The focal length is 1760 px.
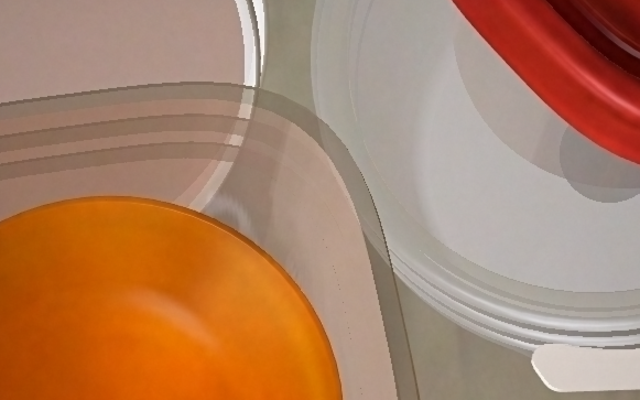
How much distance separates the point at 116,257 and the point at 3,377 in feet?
0.09

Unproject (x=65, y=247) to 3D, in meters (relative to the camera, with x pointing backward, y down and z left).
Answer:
(-0.301, 0.008, 0.044)

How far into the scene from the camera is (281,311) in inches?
11.74

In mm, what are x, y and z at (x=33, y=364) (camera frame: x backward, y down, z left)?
(-301, 28, 49)

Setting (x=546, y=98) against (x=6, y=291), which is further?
(x=6, y=291)

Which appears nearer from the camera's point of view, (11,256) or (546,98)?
(546,98)

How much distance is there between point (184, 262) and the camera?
304 millimetres

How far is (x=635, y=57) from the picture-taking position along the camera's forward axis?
0.25 meters

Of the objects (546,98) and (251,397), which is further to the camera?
(251,397)

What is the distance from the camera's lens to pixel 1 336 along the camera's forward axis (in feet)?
0.98

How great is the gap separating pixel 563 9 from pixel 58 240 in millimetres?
98

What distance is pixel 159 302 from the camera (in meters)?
0.31

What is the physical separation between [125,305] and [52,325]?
1.3cm

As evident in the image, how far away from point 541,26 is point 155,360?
96 millimetres

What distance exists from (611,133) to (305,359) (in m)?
0.07

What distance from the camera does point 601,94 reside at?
246mm

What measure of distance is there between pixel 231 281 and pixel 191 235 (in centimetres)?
1.1

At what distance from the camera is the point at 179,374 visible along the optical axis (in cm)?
30.3

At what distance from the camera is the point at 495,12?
25.4cm

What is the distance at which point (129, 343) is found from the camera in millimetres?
305

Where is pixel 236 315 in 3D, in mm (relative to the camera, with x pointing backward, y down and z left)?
(-303, 20, 14)
